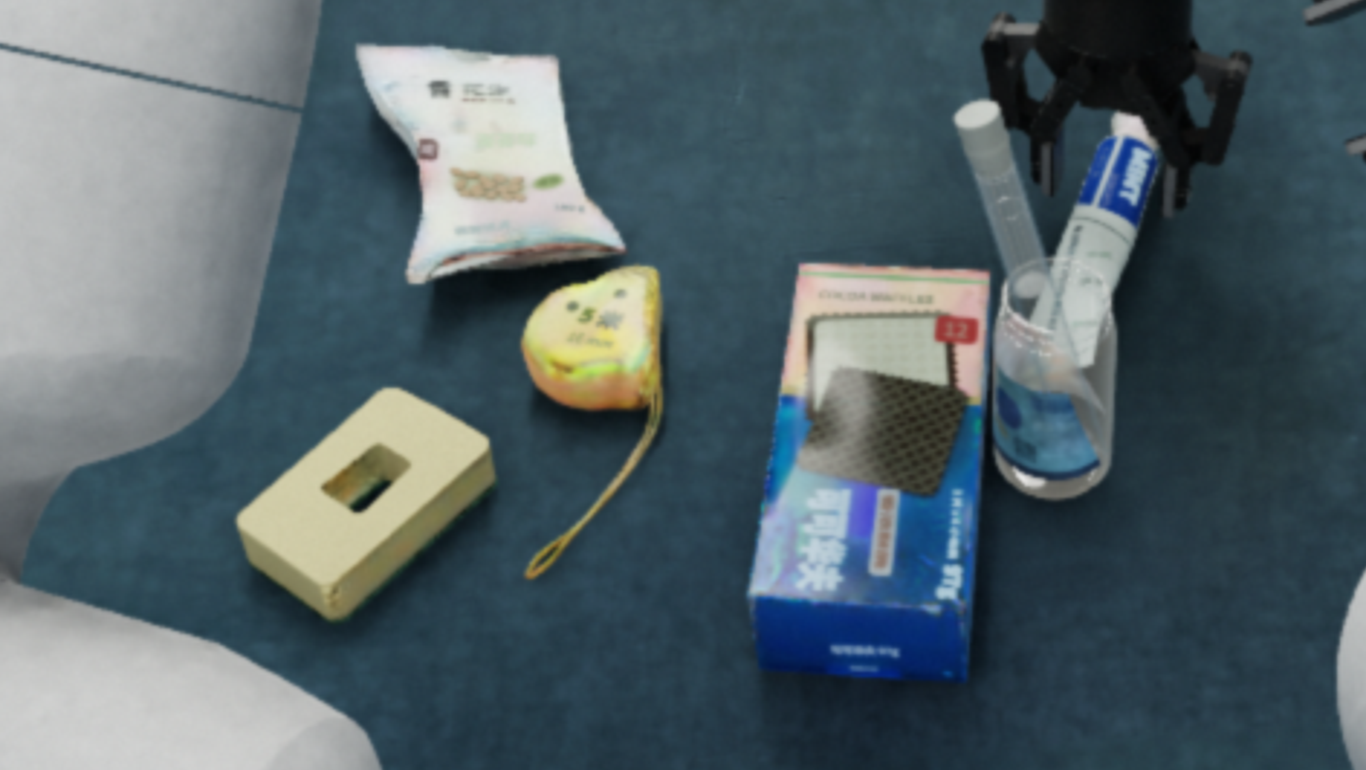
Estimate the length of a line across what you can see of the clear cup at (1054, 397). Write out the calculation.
Real size ≈ 11.8 cm
Edges: (1054, 257), (1054, 497)
Apparent size = 497 - 257 = 240 px
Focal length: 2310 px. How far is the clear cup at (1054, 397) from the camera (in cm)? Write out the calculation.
Depth = focal length · real size / apparent size = 2310 · 11.8 / 240 = 113.6 cm
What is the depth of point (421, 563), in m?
1.107
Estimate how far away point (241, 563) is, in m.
1.112
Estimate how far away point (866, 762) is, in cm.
100.8
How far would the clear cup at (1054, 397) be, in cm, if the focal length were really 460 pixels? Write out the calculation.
Depth = focal length · real size / apparent size = 460 · 11.8 / 240 = 22.6 cm
